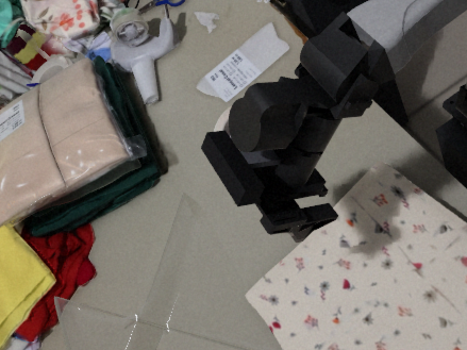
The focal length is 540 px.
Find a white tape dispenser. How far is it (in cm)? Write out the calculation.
Position in the image: (135, 59)
Opposite edges: (142, 14), (149, 104)
Size in the image = sqrt((149 - 142)^2 + (104 - 14)^2) = 90 px
Physical size ≈ 20.7 cm
Depth = focal length * physical size / size in the image = 540 * 20.7 / 90 = 124.2 cm
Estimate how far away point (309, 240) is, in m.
0.843
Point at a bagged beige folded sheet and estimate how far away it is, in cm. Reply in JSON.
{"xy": [48, 142], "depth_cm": 104.1}
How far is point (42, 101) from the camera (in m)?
1.141
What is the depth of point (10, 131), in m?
1.101
